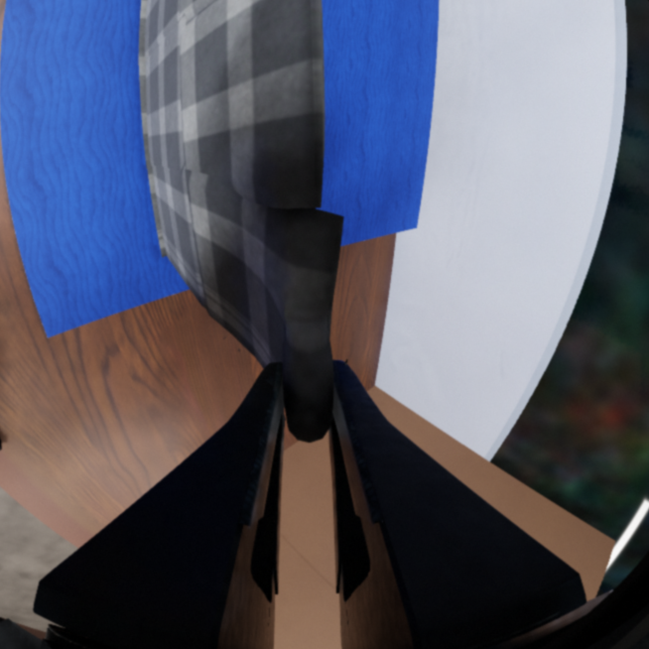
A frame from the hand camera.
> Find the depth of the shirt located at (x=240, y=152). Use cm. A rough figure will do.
9
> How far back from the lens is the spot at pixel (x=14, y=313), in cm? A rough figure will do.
24
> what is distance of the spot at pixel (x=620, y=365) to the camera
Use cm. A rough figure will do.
44
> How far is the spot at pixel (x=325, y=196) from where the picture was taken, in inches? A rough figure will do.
13
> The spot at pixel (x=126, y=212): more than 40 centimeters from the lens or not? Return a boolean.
False
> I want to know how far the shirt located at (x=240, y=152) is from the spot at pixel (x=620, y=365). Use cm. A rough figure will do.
68
